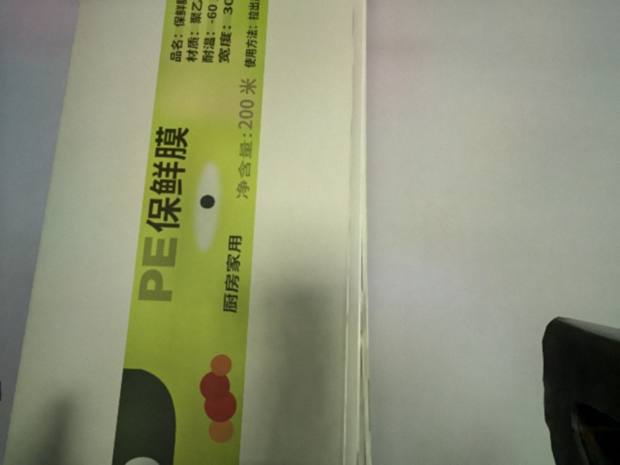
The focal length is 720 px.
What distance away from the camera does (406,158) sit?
261 millimetres

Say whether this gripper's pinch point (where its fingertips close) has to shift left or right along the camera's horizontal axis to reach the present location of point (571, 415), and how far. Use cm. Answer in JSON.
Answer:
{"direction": "right", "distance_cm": 4.2}

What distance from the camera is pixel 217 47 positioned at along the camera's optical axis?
180 mm

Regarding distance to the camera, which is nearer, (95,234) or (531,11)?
(95,234)

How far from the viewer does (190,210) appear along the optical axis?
0.545 ft

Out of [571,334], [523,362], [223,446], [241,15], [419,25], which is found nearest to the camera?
[571,334]

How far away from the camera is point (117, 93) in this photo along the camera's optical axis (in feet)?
0.58

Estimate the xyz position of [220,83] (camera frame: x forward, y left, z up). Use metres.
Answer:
(0.177, 0.022, 0.037)

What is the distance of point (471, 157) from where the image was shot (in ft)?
0.86

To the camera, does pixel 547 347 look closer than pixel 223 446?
Yes

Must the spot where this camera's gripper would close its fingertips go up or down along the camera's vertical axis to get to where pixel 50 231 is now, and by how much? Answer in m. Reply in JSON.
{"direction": "up", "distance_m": 0.020}

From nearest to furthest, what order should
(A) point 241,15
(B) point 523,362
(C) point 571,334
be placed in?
1. (C) point 571,334
2. (A) point 241,15
3. (B) point 523,362

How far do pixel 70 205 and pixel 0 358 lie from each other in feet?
0.32

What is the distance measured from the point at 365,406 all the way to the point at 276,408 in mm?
25

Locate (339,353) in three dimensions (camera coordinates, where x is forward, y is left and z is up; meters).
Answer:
(0.156, -0.006, -0.026)

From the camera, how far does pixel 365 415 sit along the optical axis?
0.17 meters

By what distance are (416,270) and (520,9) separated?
0.12m

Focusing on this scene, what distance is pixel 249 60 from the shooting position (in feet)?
0.59

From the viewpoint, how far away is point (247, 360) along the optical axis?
155 millimetres

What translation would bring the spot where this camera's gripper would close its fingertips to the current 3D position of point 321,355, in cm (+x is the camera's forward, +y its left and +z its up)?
(4.4, -0.9, -0.7)

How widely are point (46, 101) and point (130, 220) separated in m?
0.12

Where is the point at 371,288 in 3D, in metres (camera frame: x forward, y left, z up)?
(0.246, -0.021, -0.019)

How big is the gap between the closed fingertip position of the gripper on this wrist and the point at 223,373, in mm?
45

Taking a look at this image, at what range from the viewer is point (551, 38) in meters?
0.28

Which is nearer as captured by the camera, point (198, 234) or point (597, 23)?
point (198, 234)

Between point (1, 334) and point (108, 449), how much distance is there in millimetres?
108
